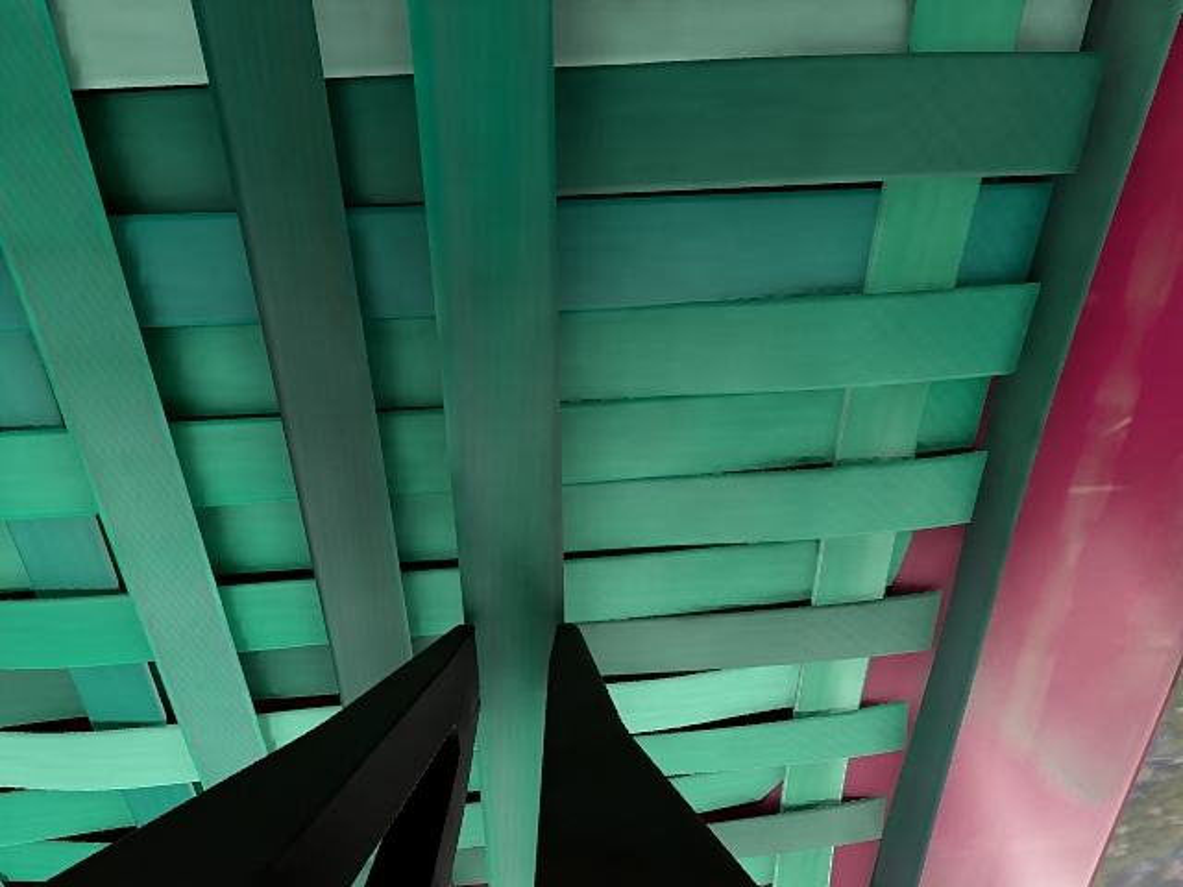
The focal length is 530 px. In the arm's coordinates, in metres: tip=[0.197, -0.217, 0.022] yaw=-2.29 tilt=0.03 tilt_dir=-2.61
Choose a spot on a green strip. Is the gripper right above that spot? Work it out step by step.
Green strip: at (111, 446)
Going straight down, the gripper lands at: (528, 586)
Gap right in the image: about -0.066 m
Gap up in the image: about 0.033 m
Image right, in the arm's axes = (cos(yaw), sin(yaw)) = (cos(-2.29), sin(-2.29)) = (-0.659, -0.752)
Image up, in the arm's axes = (-sin(yaw), cos(yaw)) = (0.752, -0.659)
Move = gap right * image right + gap up * image up = -0.066 * (-0.659, -0.752) + 0.033 * (0.752, -0.659) = (0.068, 0.028) m
New position = tip + move = (0.197, -0.217) + (0.068, 0.028) = (0.265, -0.189) m
Length of the move = sqrt(0.068^2 + 0.028^2) = 0.074 m
Lined up (within 0.02 m)? 0.074 >= 0.02, so no
